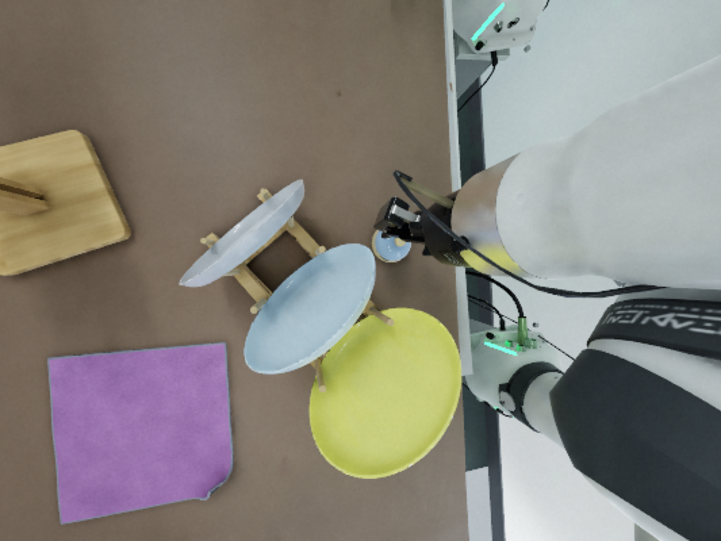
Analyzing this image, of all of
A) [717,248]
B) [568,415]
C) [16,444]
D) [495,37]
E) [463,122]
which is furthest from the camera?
[463,122]

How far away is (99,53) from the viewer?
0.33m

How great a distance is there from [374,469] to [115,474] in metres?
0.42

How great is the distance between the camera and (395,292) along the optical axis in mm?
453

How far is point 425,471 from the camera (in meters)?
0.48

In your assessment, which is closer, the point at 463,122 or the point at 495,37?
the point at 495,37

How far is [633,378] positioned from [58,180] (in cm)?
59.2

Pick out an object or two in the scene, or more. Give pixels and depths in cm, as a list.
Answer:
- light blue plate (295, 311): 30.9 cm
- white plate (277, 214): 23.2 cm
- wooden mug tree (66, 180): 31.5 cm
- purple towel (126, 417): 34.9 cm

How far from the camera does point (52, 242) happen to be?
0.31 m

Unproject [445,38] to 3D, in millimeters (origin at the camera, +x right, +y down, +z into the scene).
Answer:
(151, -421, 468)

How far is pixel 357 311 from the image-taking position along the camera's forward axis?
0.724 ft

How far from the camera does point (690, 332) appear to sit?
0.12 m

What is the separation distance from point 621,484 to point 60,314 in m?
0.58

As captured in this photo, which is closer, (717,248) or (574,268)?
(717,248)

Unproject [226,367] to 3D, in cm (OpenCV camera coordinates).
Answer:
(-21.4, 15.3, 38.2)

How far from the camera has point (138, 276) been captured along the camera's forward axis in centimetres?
35.3

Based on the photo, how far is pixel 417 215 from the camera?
0.905ft

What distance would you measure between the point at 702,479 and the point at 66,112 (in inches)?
25.69
